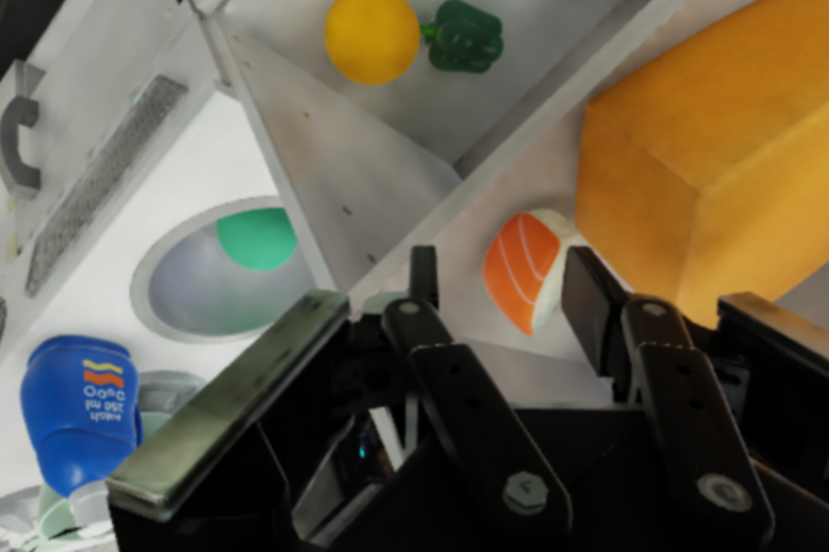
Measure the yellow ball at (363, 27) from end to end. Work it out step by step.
Physical size: about 6.3 cm
Endpoints: (336, 0), (406, 69)
Size in the image = sqrt((406 - 336)^2 + (69 - 0)^2) = 98 px
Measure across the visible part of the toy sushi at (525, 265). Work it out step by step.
Physical size: about 4.8 cm
Endpoints: (507, 319), (545, 209)
Size in the image = sqrt((545 - 507)^2 + (319 - 209)^2) = 116 px
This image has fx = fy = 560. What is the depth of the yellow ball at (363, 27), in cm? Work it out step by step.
Depth = focal length * physical size / size in the image = 560 * 6.3 / 98 = 36.0 cm
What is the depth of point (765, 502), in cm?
7.1
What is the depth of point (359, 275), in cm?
24.4
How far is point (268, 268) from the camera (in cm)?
43.0
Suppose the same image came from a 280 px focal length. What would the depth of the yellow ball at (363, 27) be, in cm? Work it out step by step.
Depth = focal length * physical size / size in the image = 280 * 6.3 / 98 = 18.0 cm
